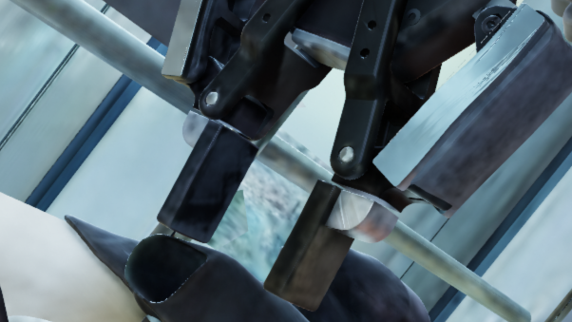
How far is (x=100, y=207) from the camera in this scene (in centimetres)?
126.1

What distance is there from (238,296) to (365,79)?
0.579m

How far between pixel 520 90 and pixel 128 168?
1.003 m

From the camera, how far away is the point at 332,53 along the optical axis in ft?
1.062

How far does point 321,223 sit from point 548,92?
0.239 ft

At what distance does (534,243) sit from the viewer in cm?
207.4

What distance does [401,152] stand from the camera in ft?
0.950

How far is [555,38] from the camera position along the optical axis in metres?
0.282

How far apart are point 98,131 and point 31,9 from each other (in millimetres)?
342

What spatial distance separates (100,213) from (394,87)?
98.3cm

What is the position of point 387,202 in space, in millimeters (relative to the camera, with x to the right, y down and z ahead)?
(29, 12, 305)

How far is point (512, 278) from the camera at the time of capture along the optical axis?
207.2 centimetres

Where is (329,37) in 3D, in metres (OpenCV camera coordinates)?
(0.013, -0.037, 0.324)

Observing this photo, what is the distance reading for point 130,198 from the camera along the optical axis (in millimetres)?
1240

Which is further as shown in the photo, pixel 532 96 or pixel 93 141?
pixel 93 141

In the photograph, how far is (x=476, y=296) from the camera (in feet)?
6.028

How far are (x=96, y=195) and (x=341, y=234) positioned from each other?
986 millimetres

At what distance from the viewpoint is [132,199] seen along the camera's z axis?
1.238 metres

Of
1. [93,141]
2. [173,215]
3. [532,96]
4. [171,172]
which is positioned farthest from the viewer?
[93,141]

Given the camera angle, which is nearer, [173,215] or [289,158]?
[173,215]

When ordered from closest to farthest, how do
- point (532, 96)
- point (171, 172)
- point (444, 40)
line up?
1. point (532, 96)
2. point (444, 40)
3. point (171, 172)

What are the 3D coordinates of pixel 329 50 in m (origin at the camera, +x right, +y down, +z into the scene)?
(0.013, -0.033, 0.324)

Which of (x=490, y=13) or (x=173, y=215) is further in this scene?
(x=173, y=215)
